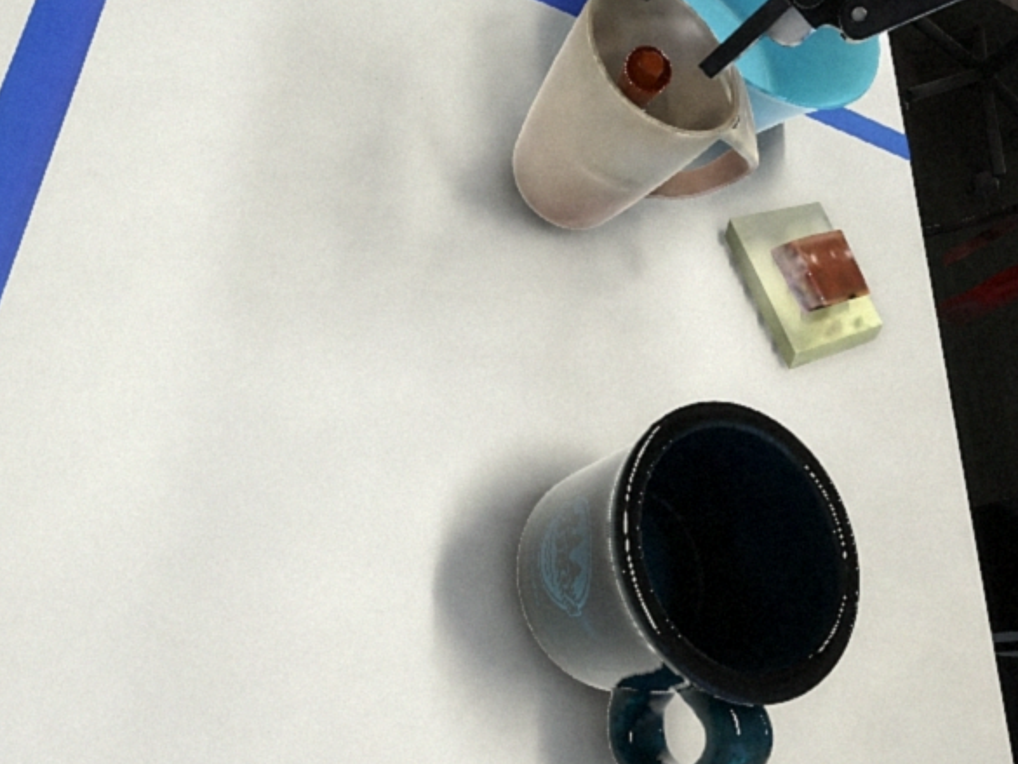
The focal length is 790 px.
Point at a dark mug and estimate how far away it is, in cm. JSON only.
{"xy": [721, 502], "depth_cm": 33.7}
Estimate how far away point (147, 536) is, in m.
0.28
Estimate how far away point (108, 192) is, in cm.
31.4
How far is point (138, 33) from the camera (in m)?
0.34
